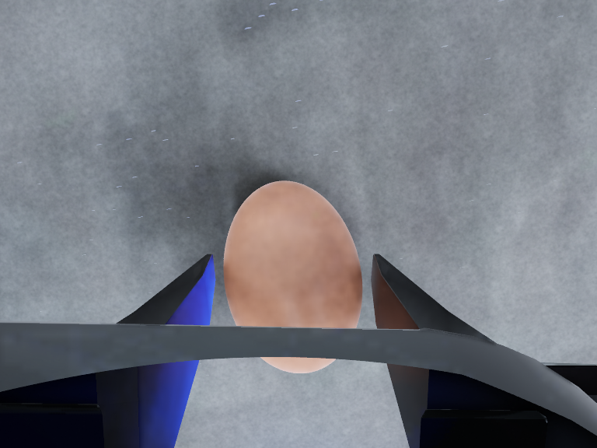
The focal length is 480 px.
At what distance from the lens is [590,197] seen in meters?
0.171

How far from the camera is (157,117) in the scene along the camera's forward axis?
0.167 meters

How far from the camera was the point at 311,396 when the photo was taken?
0.602ft

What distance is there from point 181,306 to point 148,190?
6.3 centimetres

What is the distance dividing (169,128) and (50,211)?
0.052 m

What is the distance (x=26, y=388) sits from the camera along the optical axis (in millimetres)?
22

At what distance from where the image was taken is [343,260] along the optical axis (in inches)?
5.46

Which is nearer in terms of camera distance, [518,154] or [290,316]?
[290,316]

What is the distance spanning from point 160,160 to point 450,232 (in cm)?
10.6

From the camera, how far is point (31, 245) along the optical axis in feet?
0.570

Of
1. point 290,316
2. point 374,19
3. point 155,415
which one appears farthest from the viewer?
point 374,19

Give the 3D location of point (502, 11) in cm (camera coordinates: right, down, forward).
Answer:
(6.8, -7.1, 16.1)

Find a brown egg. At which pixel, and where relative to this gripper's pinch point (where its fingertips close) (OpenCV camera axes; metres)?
[298,233], offset (0.002, -0.012, -0.022)

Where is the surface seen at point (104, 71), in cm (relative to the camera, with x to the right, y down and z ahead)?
(-6.6, -5.2, 16.4)

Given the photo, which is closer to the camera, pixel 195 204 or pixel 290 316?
pixel 290 316

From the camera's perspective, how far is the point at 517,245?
0.174 metres

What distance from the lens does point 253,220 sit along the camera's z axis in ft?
0.453

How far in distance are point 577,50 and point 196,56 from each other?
0.129m
